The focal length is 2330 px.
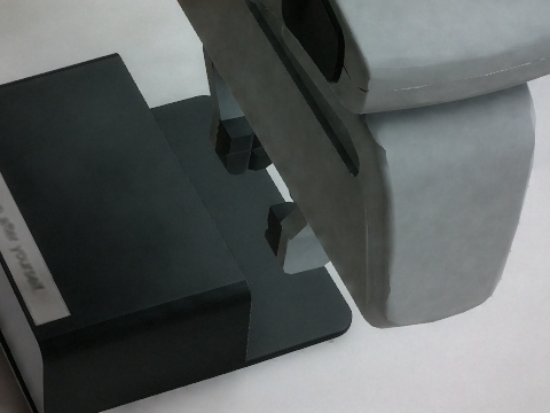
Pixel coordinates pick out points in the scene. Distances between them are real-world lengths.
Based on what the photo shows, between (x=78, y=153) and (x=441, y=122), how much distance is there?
21.6cm

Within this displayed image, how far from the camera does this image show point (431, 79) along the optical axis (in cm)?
59.4

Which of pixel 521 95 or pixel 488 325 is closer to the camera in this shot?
pixel 521 95

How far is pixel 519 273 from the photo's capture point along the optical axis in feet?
2.719

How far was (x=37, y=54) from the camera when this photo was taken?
88.8 centimetres

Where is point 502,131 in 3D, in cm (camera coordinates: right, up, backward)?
(6.0, 2.0, -61.9)

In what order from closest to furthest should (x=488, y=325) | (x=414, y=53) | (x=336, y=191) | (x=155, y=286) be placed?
(x=414, y=53), (x=336, y=191), (x=155, y=286), (x=488, y=325)

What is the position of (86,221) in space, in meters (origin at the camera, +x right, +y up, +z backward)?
(-0.063, -0.005, -0.777)

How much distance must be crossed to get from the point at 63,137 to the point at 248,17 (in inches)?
5.48

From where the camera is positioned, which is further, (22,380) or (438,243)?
(22,380)

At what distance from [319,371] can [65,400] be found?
0.089 metres

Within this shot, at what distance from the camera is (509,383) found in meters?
0.794

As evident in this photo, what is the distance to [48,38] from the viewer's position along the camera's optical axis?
89.4cm

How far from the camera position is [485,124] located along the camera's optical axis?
61.7 centimetres

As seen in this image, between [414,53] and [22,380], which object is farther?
[22,380]

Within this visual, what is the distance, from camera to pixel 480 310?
816 millimetres

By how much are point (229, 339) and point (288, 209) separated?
0.233 ft

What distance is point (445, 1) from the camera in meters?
0.599

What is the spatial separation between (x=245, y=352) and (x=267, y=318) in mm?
22

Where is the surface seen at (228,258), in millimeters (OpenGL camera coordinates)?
(-15, -17, -771)

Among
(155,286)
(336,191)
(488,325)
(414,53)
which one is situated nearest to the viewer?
(414,53)

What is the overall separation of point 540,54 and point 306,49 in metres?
0.061

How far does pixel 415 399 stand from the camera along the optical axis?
0.787m
